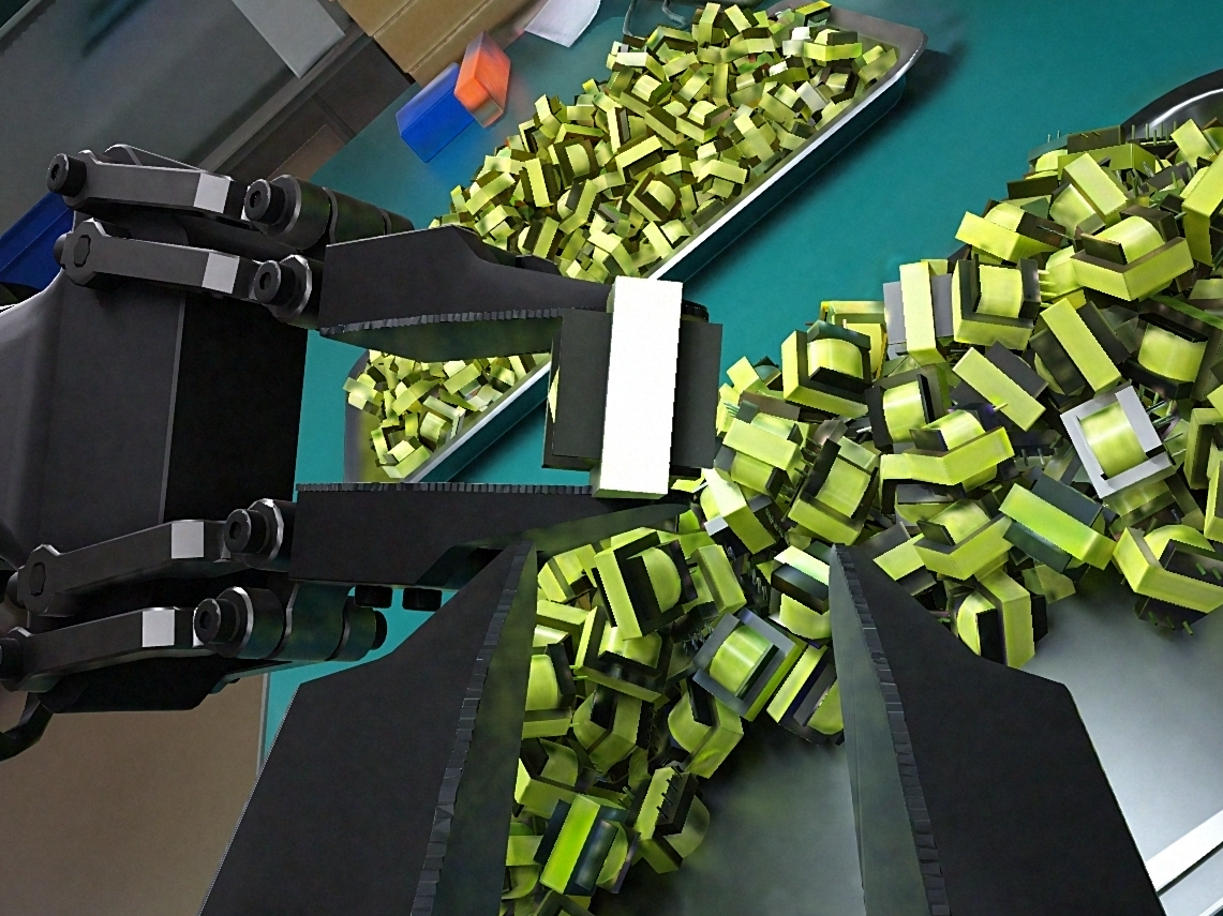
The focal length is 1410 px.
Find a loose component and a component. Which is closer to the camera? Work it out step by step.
Loose component: at (946, 447), depth ≈ 34.5 cm
Component: at (641, 355), depth ≈ 15.9 cm
Comparison: 15.9 < 34.5
Answer: component
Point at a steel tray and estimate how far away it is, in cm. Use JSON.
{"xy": [795, 166], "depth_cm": 69.1}
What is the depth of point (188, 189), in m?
0.207
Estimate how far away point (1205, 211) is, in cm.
33.5
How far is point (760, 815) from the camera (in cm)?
37.0
